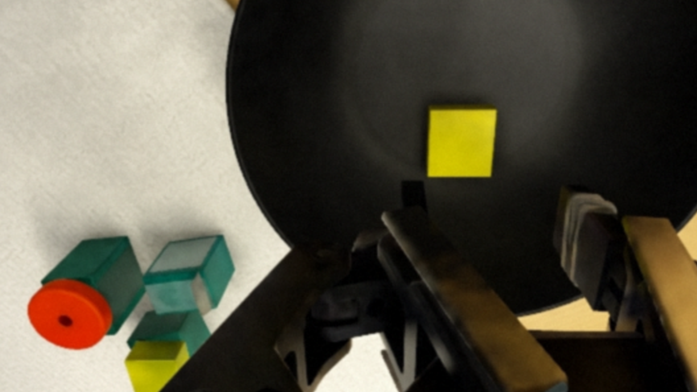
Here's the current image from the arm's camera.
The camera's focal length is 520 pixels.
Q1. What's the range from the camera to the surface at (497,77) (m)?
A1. about 0.229 m

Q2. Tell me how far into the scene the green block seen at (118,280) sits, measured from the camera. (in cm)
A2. about 26.6 cm

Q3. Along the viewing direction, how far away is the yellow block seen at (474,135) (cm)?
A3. about 23.2 cm

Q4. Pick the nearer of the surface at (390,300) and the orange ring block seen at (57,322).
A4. the surface at (390,300)

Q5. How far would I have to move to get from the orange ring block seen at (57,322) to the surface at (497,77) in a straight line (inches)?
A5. about 9.0 in

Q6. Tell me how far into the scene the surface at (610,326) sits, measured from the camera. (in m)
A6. about 0.129 m

